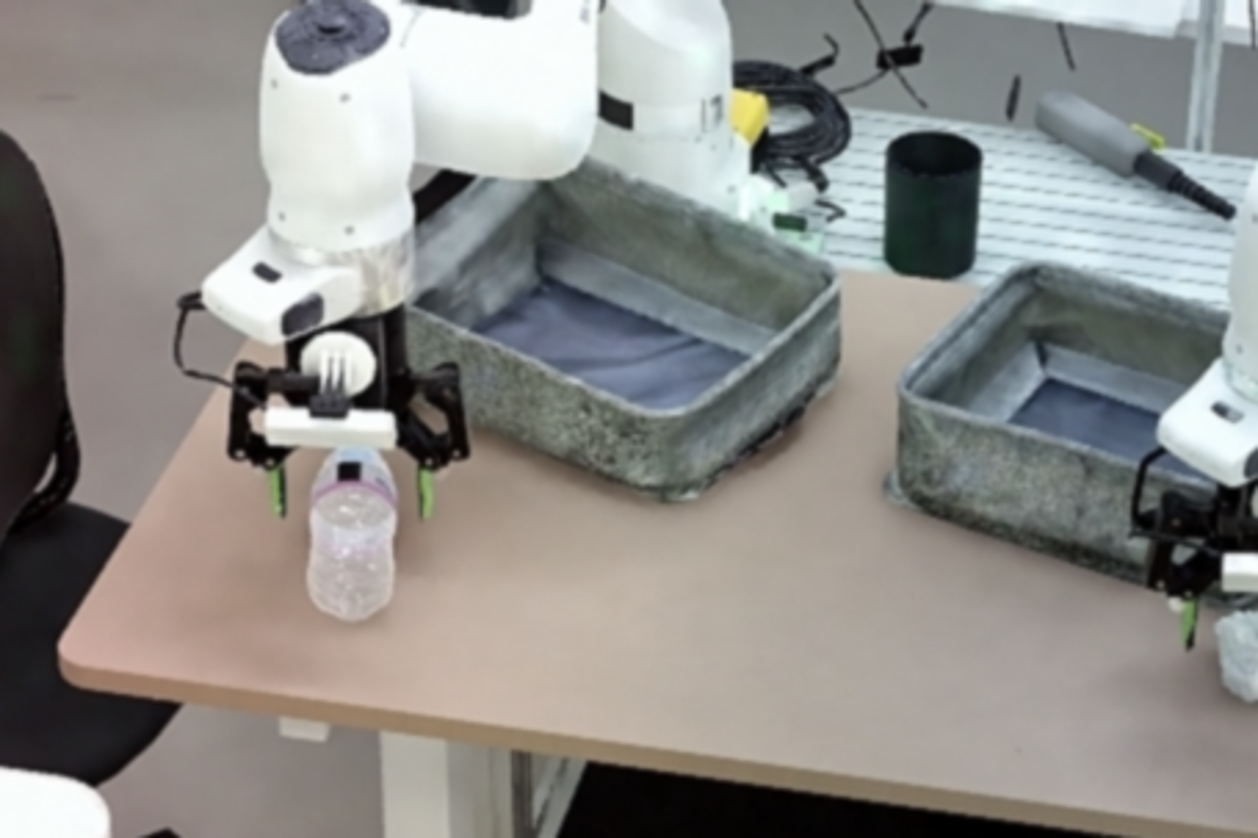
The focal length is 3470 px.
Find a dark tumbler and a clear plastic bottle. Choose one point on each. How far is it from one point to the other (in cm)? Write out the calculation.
Dark tumbler: at (944, 170), depth: about 290.2 cm
Clear plastic bottle: at (344, 518), depth: about 220.7 cm
Gap in the image plane: about 48.0 cm
Depth gap = 290.2 - 220.7 = 69.5 cm
Total distance = sqrt(gap in the image plane^2 + depth gap^2) = sqrt(48.0^2 + 69.5^2) = 84.5 cm
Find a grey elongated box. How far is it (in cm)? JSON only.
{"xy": [1110, 153], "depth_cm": 303.5}
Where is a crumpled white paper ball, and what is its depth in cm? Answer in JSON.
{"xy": [1240, 643], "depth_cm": 219.4}
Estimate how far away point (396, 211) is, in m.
2.097
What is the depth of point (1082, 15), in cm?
304.4
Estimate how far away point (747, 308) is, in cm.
249.6
